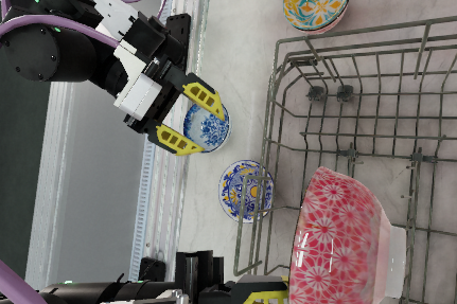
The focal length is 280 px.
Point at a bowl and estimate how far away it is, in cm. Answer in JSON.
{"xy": [344, 256], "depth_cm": 15.4}
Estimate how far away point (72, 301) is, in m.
0.19
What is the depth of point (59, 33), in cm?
27.3
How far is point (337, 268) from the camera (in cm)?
15.3
